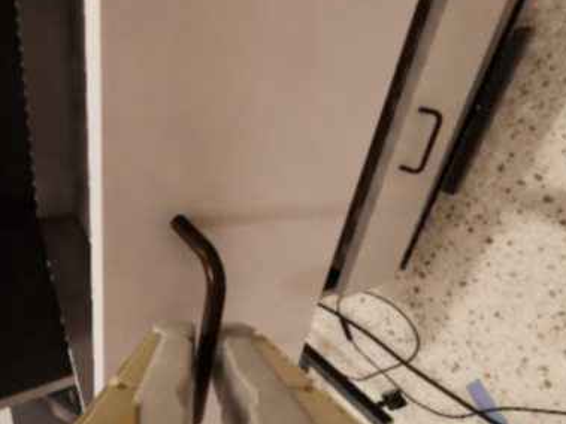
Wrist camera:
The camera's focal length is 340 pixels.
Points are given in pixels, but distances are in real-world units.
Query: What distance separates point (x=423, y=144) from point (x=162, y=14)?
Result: 56 cm.
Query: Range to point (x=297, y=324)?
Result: 23 cm.
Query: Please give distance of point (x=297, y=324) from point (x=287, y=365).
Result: 12 cm.
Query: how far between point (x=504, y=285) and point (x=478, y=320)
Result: 8 cm.
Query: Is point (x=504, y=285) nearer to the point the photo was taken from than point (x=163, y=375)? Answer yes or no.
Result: No.
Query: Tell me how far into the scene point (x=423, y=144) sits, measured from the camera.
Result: 60 cm.
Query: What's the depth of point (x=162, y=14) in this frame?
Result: 9 cm.
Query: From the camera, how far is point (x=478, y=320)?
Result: 76 cm.
